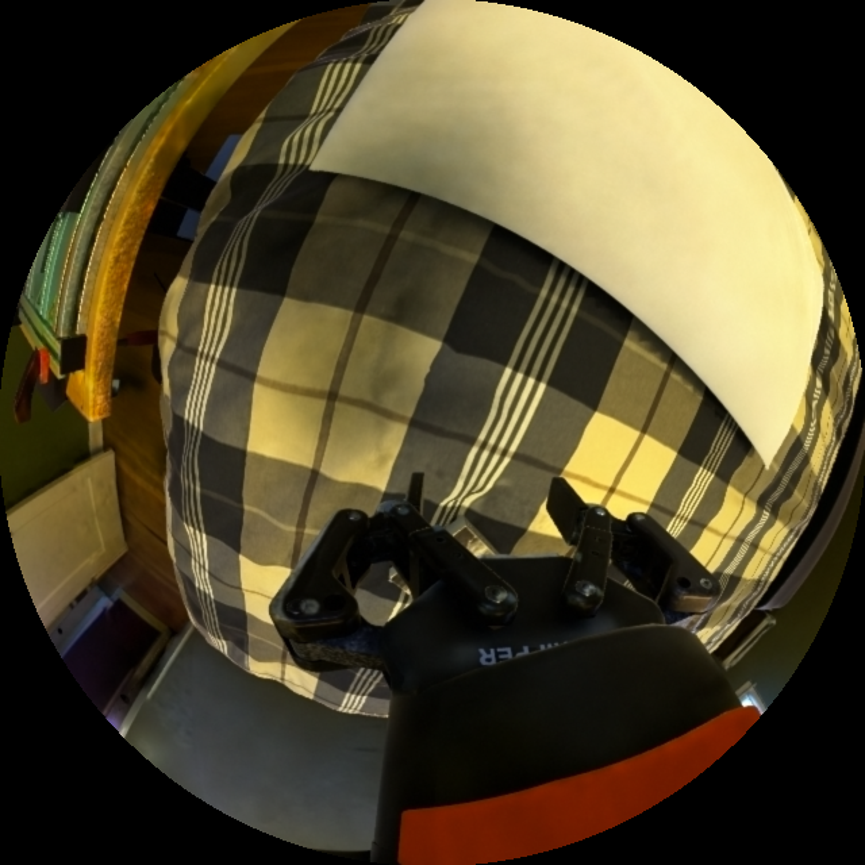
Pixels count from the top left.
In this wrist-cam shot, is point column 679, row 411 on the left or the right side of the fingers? Right
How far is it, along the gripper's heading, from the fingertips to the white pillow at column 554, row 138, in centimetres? Approx. 1.7 centimetres
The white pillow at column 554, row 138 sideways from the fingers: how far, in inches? Right by 1.9 inches
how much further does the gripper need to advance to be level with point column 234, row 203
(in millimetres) Approx. 112 millimetres
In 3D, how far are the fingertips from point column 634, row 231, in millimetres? Approx. 203 millimetres
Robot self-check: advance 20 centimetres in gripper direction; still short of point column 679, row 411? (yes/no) No
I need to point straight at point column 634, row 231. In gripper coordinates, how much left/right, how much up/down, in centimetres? Right by 10.9 centimetres / up by 17.0 centimetres
